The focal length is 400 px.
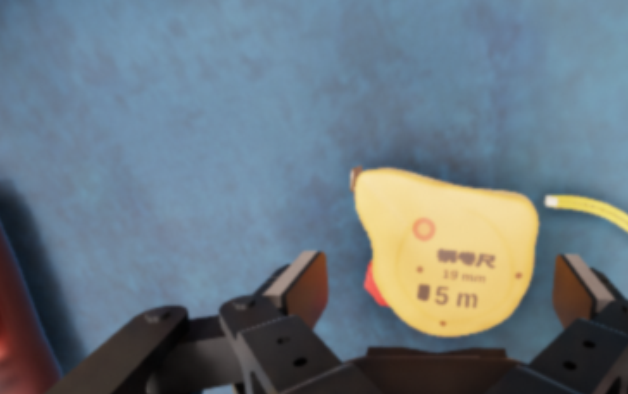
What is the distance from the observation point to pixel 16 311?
0.770 ft

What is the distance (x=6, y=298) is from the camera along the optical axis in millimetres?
231

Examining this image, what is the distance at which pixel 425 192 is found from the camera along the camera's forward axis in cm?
14.8

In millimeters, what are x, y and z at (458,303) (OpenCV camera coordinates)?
(62, 43, 150)

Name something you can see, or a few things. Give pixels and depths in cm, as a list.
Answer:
- yellow tape measure (432, 239): 14.9 cm

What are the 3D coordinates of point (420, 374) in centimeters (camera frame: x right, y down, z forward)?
(2.3, 3.5, 7.6)

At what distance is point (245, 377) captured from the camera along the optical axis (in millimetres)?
95

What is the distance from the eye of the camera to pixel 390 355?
0.279ft

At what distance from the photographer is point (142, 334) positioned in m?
0.11

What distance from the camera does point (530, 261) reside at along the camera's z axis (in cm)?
13.9

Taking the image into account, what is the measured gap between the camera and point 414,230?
0.497 feet
